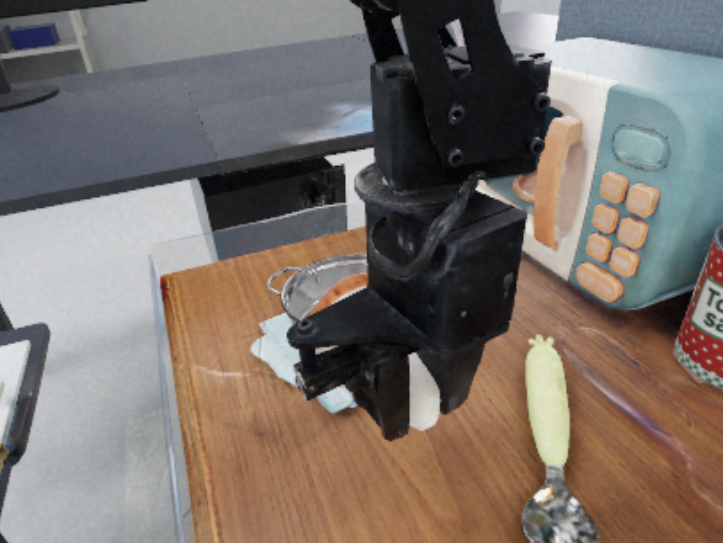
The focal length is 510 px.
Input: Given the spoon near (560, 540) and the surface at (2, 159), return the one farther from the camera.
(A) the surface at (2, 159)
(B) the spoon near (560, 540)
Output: A
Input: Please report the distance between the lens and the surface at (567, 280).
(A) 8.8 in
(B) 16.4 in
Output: B
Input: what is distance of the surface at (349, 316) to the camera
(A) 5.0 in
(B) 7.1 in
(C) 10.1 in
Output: B
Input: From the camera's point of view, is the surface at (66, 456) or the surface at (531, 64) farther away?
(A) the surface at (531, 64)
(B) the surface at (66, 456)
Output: B
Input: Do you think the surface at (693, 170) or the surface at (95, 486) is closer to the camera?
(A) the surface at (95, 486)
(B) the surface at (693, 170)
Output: B
